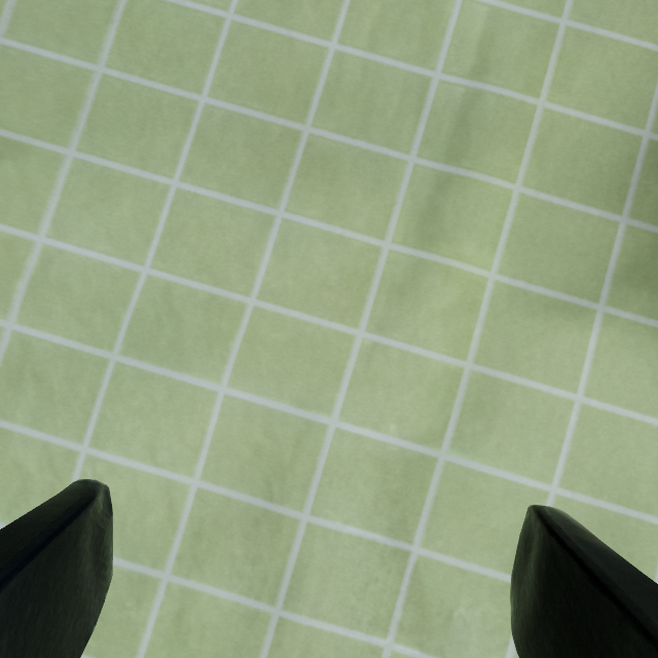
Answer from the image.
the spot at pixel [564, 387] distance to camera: 25.1 cm.
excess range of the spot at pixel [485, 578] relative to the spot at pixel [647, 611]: 16.8 cm.
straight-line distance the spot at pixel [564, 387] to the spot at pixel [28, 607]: 21.8 cm.
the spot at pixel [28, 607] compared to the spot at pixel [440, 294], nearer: The spot at pixel [28, 607].
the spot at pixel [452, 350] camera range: 25.4 cm.
